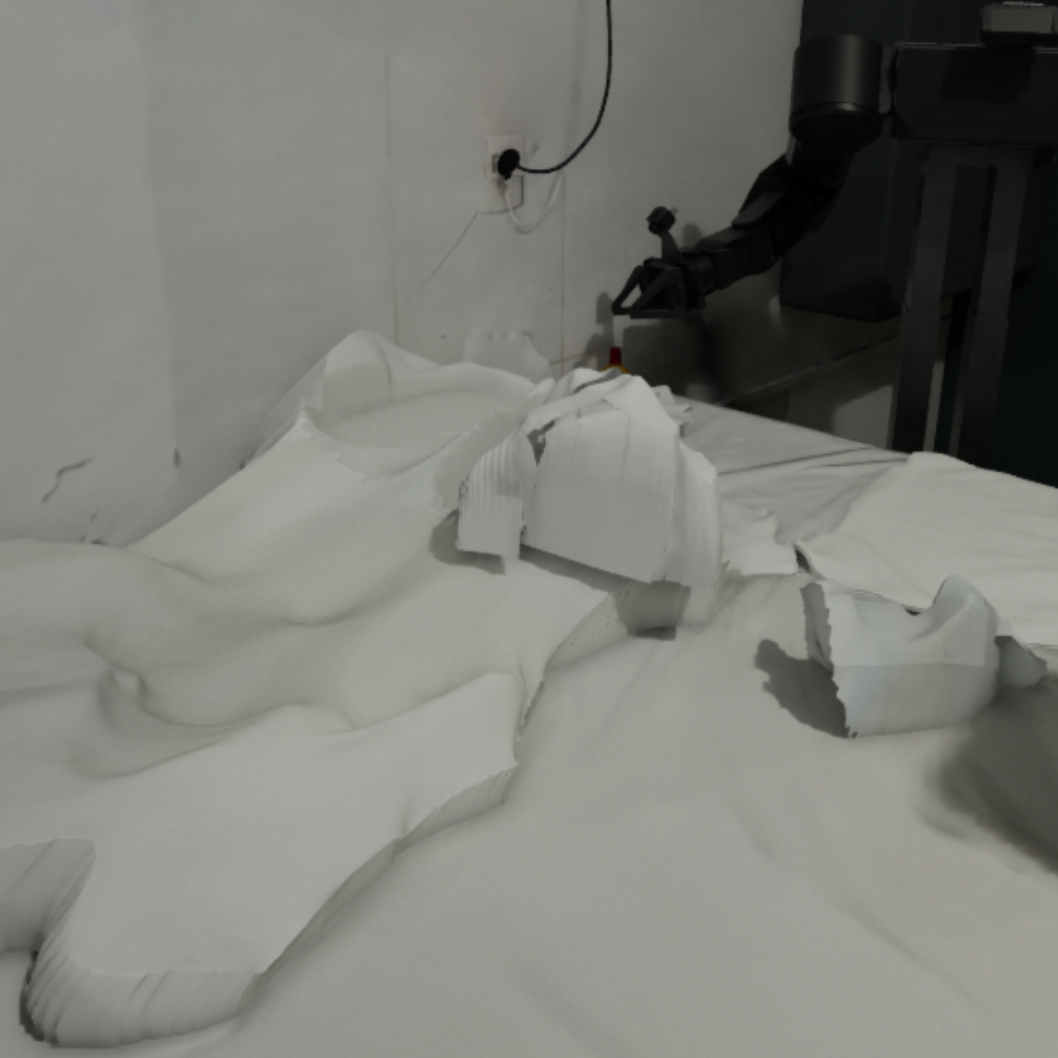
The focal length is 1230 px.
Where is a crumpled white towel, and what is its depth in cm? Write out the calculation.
Position in the image: (601, 517)
Edges: (488, 449), (720, 491)
Span in pixels = √((720 - 488)² + (491 - 449)²) = 236 px
Actual span ≈ 19.7 cm
Distance = focal length · actual span / span in pixels = 1230 · 19.7 / 236 = 102.7 cm
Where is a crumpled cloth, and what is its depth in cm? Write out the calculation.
Position in the image: (950, 675)
Edges: (816, 661), (1019, 639)
Span in pixels = √((1019 - 816)² + (661 - 639)²) = 204 px
Actual span ≈ 16.5 cm
Distance = focal length · actual span / span in pixels = 1230 · 16.5 / 204 = 99.5 cm
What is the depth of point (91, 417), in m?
1.210
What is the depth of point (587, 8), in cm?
163.2
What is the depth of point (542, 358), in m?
1.730
